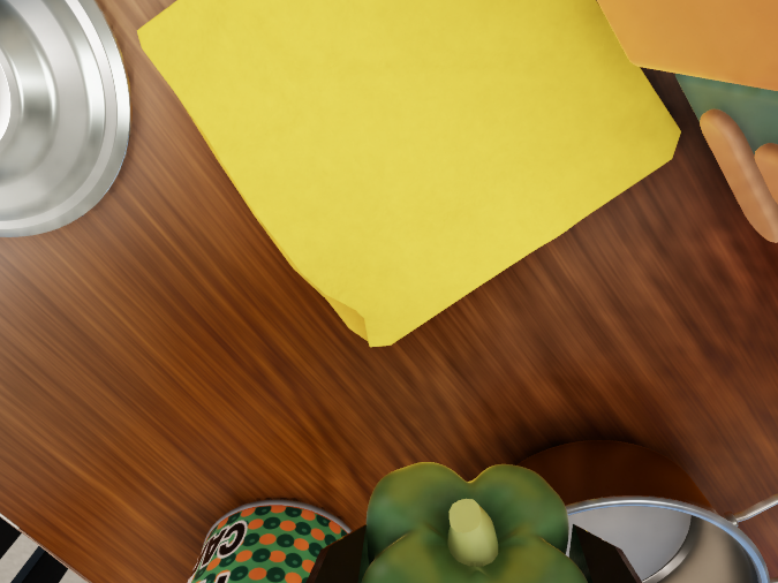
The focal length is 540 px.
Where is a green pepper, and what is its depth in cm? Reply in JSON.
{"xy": [500, 563], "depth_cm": 10.2}
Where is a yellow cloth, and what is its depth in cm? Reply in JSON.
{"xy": [353, 66], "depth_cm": 14.0}
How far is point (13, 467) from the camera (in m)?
0.200
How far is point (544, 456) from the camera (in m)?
0.187
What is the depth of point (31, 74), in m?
0.139
